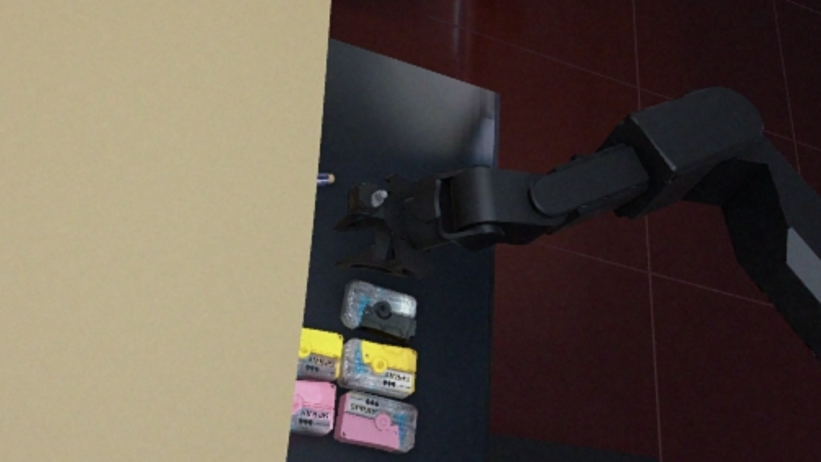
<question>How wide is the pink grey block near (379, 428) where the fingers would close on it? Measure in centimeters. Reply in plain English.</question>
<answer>5.8 centimetres or so.</answer>
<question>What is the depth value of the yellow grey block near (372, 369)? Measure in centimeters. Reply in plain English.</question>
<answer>It's roughly 95.3 centimetres from the lens.</answer>
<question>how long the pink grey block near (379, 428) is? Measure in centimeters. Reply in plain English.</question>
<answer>9.3 centimetres or so.</answer>
